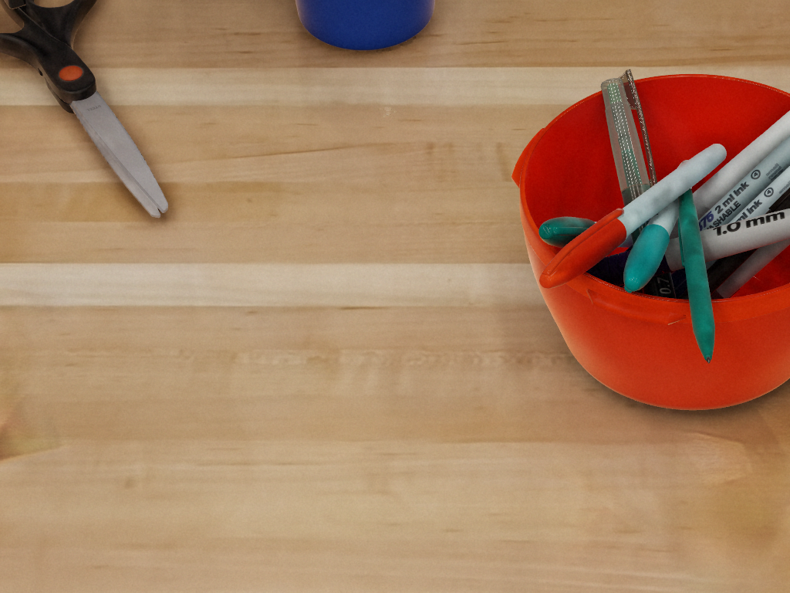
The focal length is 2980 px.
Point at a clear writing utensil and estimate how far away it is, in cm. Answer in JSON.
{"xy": [620, 106], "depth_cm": 120.4}
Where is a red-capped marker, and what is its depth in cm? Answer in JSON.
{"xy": [654, 205], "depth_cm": 116.7}
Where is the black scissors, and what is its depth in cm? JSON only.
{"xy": [65, 72], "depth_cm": 134.3}
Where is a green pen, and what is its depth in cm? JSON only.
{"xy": [693, 269], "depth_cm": 112.8}
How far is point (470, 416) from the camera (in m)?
1.198
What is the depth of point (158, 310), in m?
1.249
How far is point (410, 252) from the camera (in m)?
1.270
